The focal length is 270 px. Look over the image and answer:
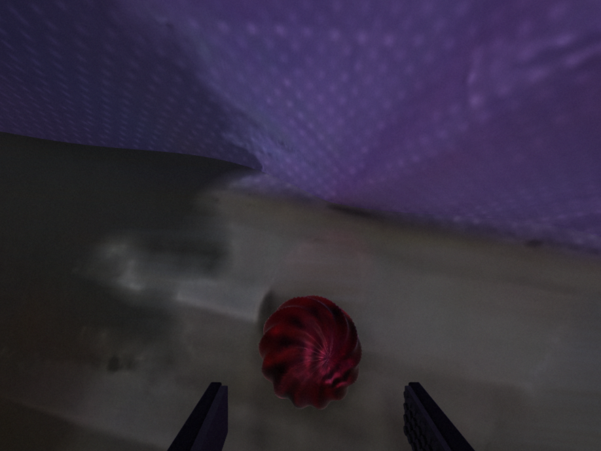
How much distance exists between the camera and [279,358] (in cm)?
14.1

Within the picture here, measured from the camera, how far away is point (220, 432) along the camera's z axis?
0.10 metres

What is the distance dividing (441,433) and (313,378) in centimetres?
6.1

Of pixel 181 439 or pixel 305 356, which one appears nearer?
pixel 181 439

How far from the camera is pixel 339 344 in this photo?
0.464ft

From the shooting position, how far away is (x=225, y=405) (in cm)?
11.1

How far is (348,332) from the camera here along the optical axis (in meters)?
0.15

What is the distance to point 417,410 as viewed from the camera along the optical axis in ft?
0.34

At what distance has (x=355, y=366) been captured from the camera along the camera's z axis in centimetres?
14.5

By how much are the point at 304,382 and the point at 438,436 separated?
0.06 meters

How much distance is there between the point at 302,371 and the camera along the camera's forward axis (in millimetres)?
135

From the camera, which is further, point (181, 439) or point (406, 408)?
point (406, 408)

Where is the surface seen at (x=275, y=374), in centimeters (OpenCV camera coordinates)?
(-1.3, 8.1, 14.2)

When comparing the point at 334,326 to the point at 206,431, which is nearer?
the point at 206,431

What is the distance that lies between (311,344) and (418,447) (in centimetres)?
5.7

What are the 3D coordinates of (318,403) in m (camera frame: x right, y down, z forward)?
(0.009, 0.093, 0.139)

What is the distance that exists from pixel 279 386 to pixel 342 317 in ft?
0.16
